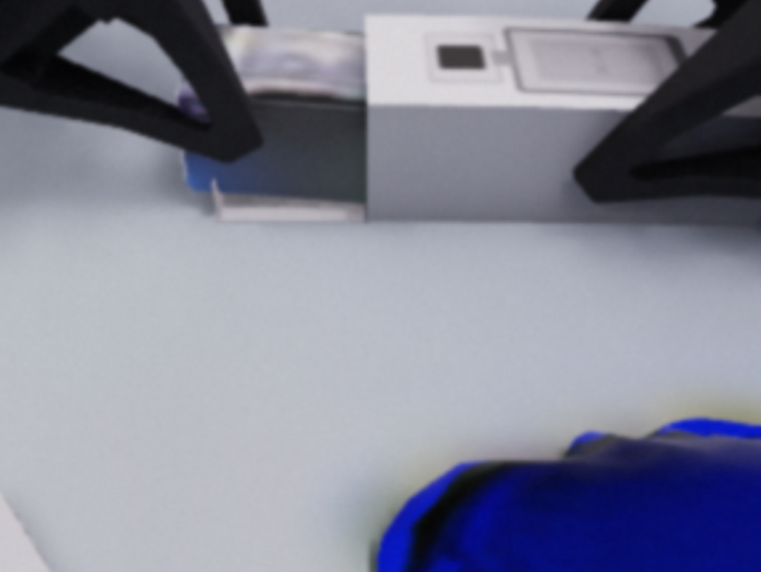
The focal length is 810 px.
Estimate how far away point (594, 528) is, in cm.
13.3
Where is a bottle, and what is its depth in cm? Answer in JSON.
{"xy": [283, 91], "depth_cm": 21.0}
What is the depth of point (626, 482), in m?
0.135
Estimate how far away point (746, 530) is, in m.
0.113
